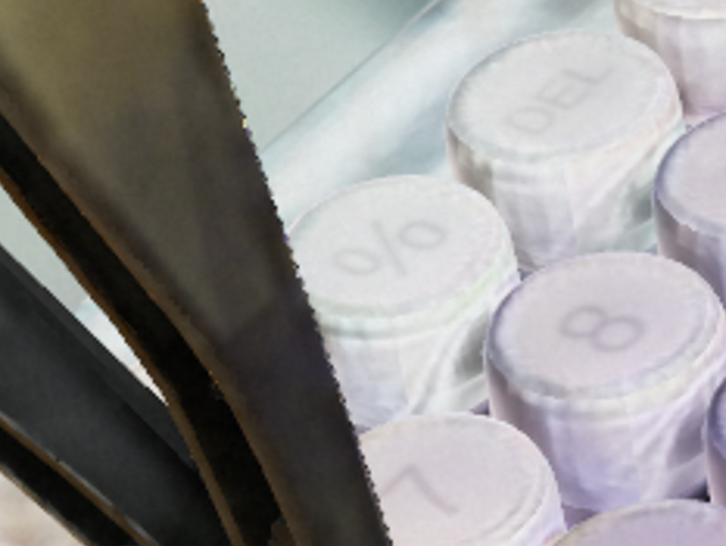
Query: Give me the depth of point (313, 151). In millimeters, please.
Result: 530
Query: Report the depth value at point (659, 519). In millimeters, please.
Result: 474
Query: Depth to point (493, 188), please. In millimeters, please.
Result: 511
Query: How much distance separates the camera from point (303, 472), in millimeters?
Result: 460
Query: how far away is point (278, 238) from the camera in this shot
In millimeters, please.
Result: 452
